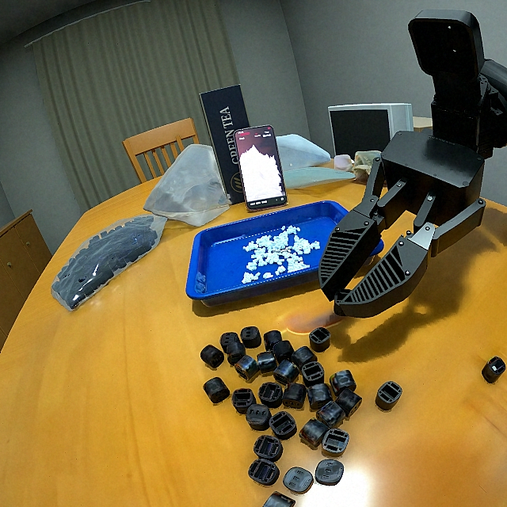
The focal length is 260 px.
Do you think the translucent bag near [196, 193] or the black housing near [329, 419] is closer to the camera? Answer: the black housing
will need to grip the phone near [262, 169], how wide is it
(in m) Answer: 0.078 meters
